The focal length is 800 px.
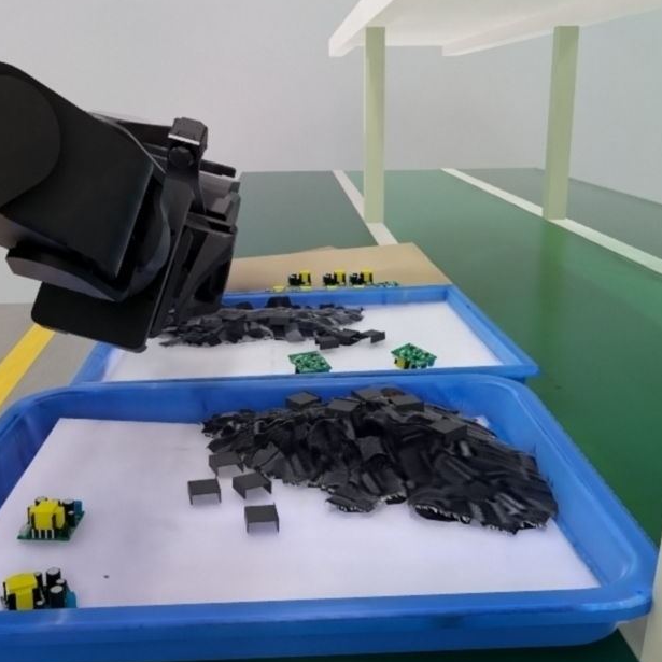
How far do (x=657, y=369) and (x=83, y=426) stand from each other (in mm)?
583

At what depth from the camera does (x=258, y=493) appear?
58.1 cm

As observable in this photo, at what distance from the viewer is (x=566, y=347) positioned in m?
0.930

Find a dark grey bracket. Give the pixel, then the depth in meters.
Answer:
(252, 483), 0.571 meters

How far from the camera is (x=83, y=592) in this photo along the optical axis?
0.455 m

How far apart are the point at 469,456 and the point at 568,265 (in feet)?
2.872

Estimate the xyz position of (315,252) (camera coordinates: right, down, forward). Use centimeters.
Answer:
(-2.7, -14.0, 143.2)

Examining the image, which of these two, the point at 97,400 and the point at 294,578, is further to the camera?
the point at 97,400

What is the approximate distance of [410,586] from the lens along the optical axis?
0.466 metres

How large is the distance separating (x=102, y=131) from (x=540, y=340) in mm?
704

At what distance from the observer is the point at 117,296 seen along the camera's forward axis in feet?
1.298

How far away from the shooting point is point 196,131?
1.988 ft

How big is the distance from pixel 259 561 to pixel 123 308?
0.175m

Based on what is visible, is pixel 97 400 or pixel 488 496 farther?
pixel 97 400

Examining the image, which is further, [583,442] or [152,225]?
[583,442]

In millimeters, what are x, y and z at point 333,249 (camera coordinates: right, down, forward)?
(4, -151, 1478)

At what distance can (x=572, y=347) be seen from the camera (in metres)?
0.930

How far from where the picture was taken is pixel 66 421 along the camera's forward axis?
681 mm

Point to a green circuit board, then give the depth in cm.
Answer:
[67,521], 51.5 cm
